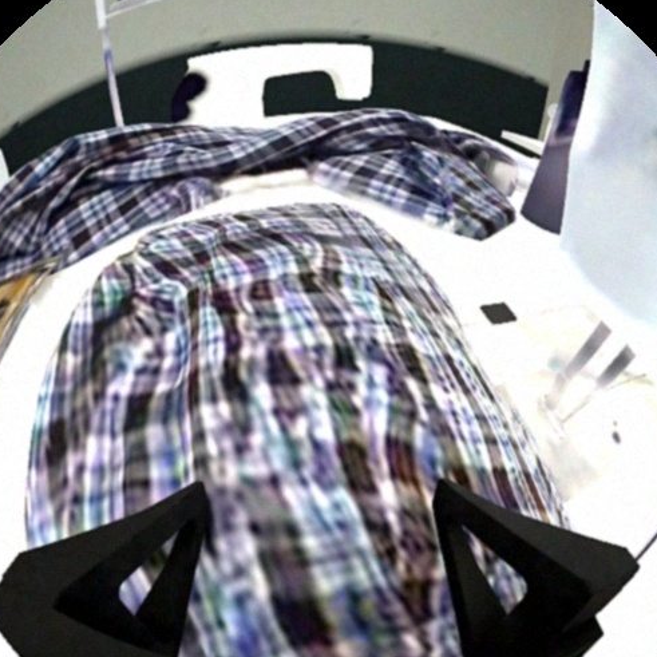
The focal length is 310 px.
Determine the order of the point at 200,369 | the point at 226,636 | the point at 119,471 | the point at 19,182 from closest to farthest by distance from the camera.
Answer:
the point at 226,636
the point at 119,471
the point at 200,369
the point at 19,182

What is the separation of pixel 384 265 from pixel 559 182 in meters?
0.258

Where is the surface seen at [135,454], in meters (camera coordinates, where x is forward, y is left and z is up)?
(0.113, 0.087, -0.055)

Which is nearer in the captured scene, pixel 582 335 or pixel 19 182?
pixel 582 335

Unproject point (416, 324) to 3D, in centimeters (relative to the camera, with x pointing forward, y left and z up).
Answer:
(16.6, -4.8, 0.3)

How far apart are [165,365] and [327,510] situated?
10.6 centimetres

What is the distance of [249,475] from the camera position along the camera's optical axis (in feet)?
0.378

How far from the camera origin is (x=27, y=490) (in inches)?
3.48

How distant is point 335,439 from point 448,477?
52 mm

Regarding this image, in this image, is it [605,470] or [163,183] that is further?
[163,183]

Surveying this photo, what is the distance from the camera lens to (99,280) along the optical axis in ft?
0.671

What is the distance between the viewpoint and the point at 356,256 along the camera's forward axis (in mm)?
210

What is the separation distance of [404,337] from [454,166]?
0.873 feet

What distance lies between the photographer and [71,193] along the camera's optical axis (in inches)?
9.99

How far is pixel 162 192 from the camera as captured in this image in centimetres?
28.9

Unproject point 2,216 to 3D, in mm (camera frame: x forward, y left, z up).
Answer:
(202, 381, 148)

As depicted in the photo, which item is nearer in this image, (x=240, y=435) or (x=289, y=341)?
(x=240, y=435)

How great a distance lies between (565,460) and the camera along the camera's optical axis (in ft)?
0.387

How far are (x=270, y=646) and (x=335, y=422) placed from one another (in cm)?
9.9

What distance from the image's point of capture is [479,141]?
35.5cm

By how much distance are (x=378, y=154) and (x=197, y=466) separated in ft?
1.145

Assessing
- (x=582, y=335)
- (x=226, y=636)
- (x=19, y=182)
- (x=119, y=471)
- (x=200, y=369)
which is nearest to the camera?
(x=226, y=636)

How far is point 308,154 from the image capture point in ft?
1.103
